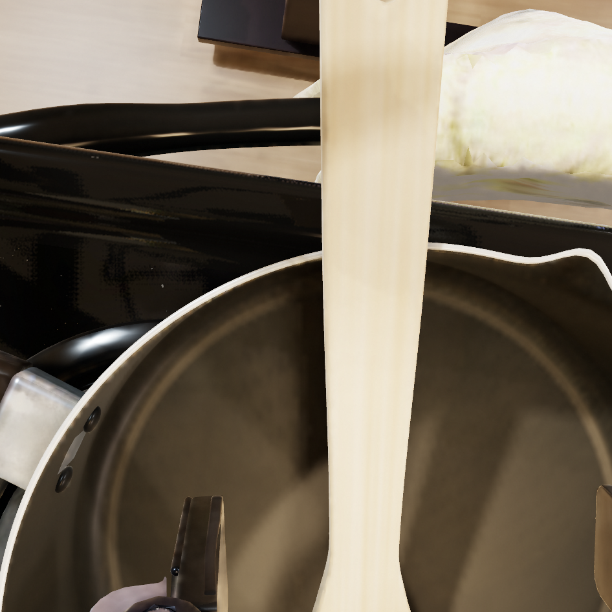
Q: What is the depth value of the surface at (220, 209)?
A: 29.8 cm or so.
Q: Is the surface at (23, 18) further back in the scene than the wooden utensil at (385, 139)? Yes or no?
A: yes
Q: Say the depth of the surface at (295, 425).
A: Roughly 29.2 cm.
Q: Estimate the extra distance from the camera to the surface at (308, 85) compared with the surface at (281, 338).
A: About 91.5 cm.
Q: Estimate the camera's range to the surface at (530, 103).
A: Depth: 36.8 cm.
